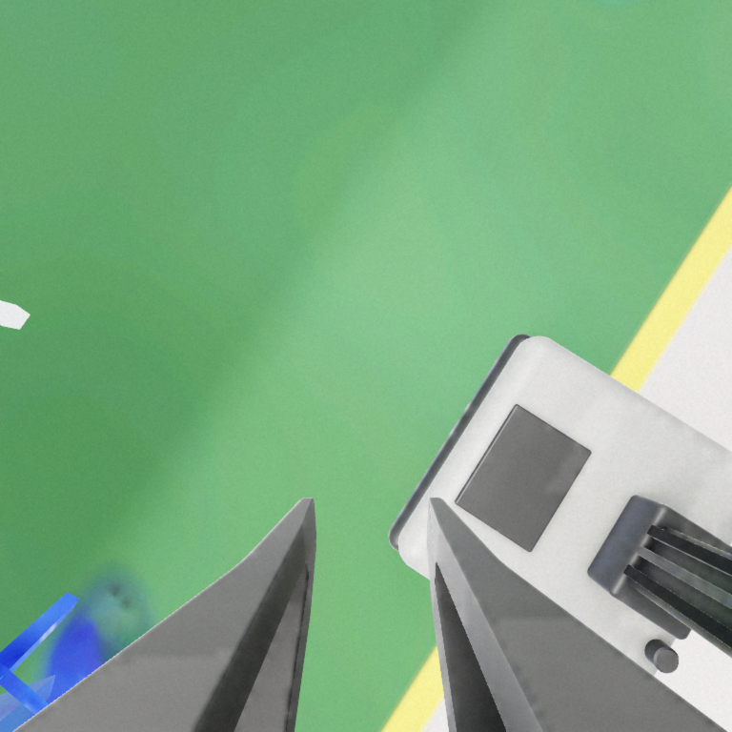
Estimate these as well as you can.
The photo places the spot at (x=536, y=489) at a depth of 29.9 inches.
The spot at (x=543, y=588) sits 29.6 inches from the camera.
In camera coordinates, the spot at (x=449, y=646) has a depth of 3.5 inches.
